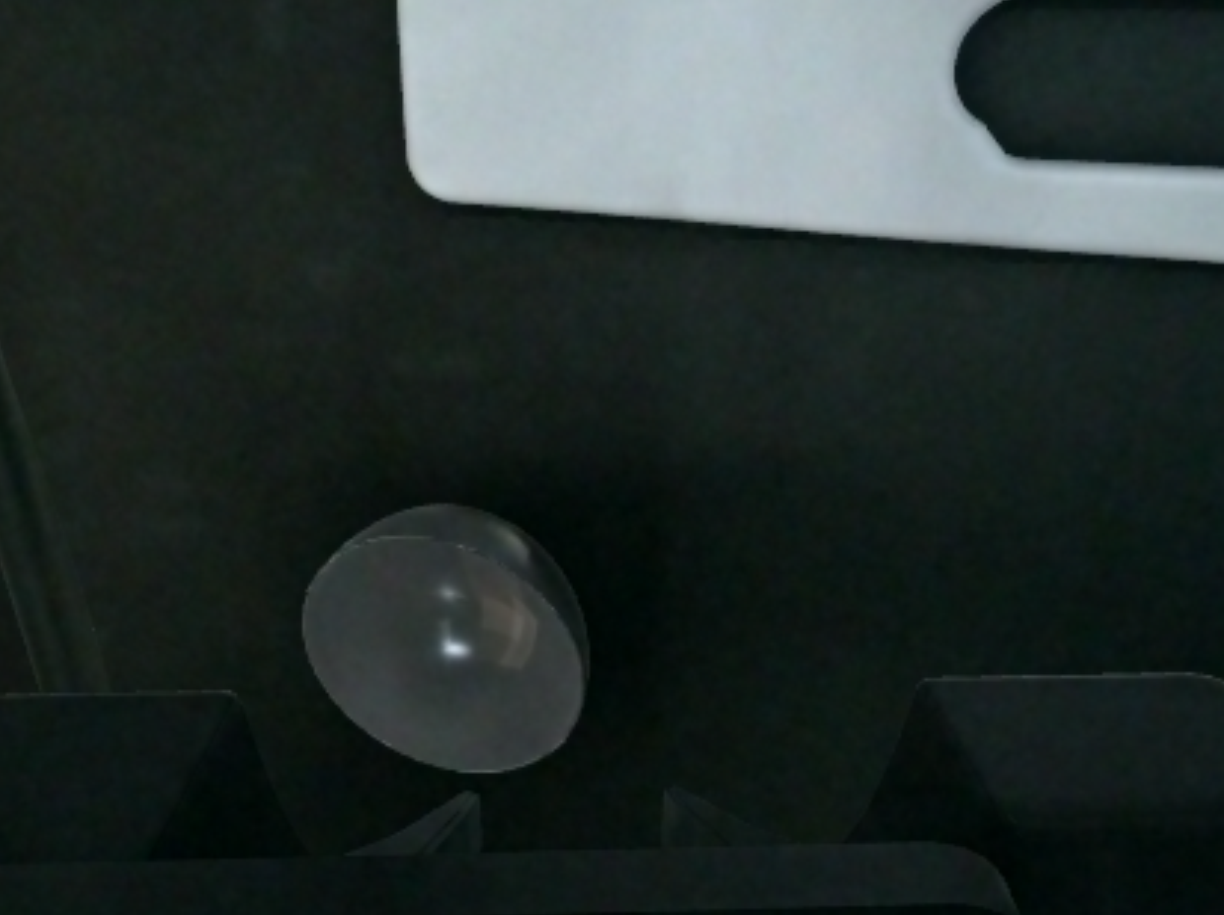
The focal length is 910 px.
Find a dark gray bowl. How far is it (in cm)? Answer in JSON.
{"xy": [440, 658], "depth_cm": 22.0}
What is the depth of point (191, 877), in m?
0.040
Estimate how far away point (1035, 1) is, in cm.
14.6
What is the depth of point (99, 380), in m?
0.222
